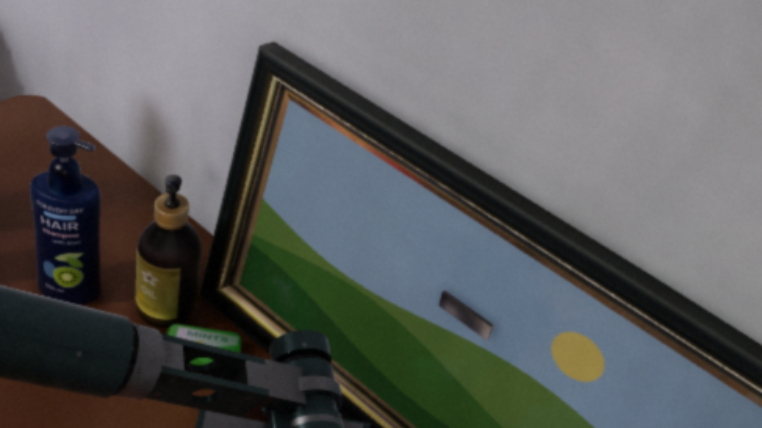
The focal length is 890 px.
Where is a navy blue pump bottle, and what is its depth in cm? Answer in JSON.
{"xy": [64, 194], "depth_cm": 97.7}
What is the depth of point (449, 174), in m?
0.823
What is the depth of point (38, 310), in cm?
53.0
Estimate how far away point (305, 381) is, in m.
0.639
